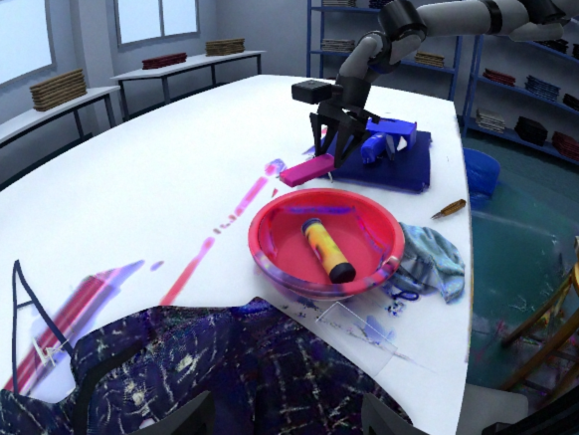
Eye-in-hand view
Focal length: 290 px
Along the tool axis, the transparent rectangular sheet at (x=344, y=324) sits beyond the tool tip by 16.7 centimeters.
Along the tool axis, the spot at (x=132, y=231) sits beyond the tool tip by 30.0 centimeters.
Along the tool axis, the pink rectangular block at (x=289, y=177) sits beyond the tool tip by 32.2 centimeters.
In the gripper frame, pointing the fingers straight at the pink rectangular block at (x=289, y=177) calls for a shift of 0.8 centimeters left and 8.7 centimeters up.
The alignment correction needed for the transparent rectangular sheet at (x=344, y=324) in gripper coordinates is 5.3 centimeters right and 5.7 centimeters down.
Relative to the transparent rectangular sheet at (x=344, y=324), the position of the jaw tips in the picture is lower.
